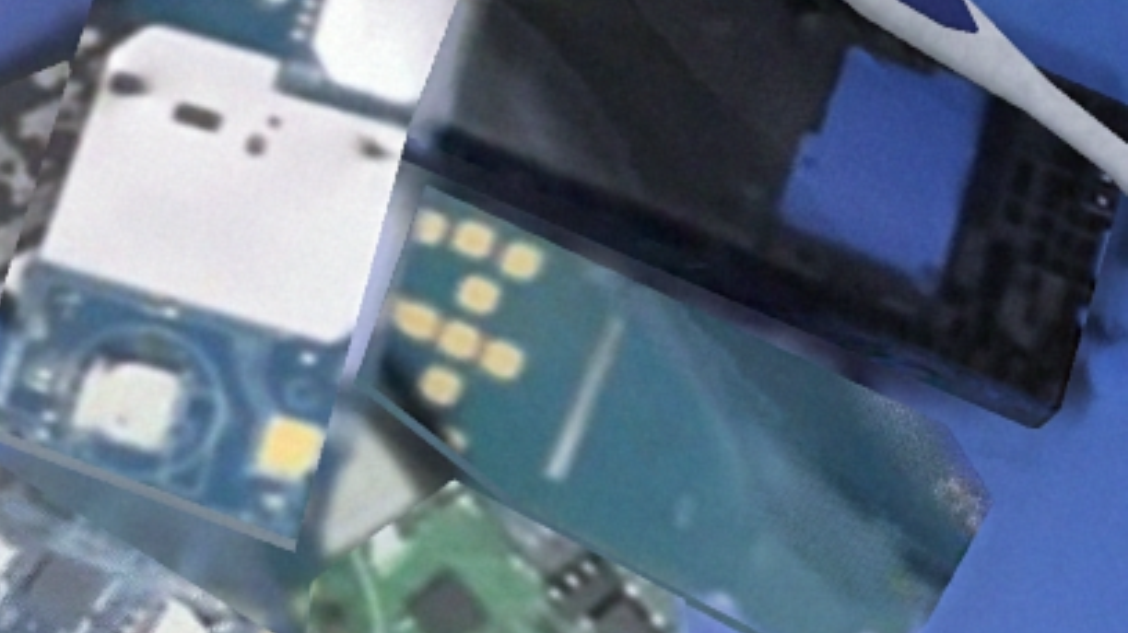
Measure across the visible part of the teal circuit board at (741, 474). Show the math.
Physical span ≈ 8.1 cm
Edge pixels: (387, 289), (947, 583)
Span in the image = √((947 - 387)² + (583 - 289)²) = 632 px
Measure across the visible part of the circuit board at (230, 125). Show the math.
Physical span ≈ 4.3 cm
Edge pixels: (69, 75), (395, 178)
Span in the image = √((395 - 69)² + (178 - 75)²) = 342 px
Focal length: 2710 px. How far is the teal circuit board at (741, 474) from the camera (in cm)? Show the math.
Distance from the camera = focal length × physical span / span in the image = 2710 × 8.1 / 632 = 34.7 cm
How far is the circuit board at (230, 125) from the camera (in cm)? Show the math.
Distance from the camera = focal length × physical span / span in the image = 2710 × 4.3 / 342 = 34.1 cm
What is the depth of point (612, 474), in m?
0.345
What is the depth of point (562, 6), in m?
0.365
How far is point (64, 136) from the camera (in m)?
0.341
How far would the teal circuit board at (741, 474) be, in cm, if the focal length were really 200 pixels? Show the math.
Distance from the camera = focal length × physical span / span in the image = 200 × 8.1 / 632 = 2.6 cm
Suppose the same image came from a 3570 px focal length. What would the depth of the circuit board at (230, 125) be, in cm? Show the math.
Distance from the camera = focal length × physical span / span in the image = 3570 × 4.3 / 342 = 44.9 cm
